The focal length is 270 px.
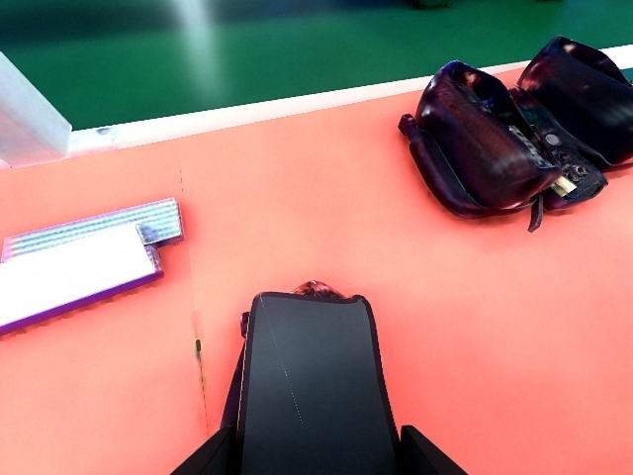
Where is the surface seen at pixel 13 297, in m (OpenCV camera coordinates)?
(-0.148, 0.029, 0.131)

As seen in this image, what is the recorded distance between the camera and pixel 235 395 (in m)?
0.113

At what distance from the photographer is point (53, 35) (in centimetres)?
28.3

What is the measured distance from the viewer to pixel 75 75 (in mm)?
255

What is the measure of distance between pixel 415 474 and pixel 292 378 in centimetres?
3.5

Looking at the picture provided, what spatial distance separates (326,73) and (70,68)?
24.9 cm

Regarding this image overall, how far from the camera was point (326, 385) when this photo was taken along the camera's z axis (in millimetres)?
70

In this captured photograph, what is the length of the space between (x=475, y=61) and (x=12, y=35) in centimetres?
49.2

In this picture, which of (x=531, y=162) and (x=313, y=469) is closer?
(x=313, y=469)

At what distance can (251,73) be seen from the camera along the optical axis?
26.9 centimetres

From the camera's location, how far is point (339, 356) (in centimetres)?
7.3

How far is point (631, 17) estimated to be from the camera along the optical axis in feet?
1.177

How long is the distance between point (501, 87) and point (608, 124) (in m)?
0.075

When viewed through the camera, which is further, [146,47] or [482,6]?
[482,6]

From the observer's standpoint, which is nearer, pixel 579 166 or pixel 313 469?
pixel 313 469

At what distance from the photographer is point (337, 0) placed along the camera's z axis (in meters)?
0.344

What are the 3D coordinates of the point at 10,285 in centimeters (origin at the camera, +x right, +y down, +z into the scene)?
(-15.3, 2.4, 13.4)
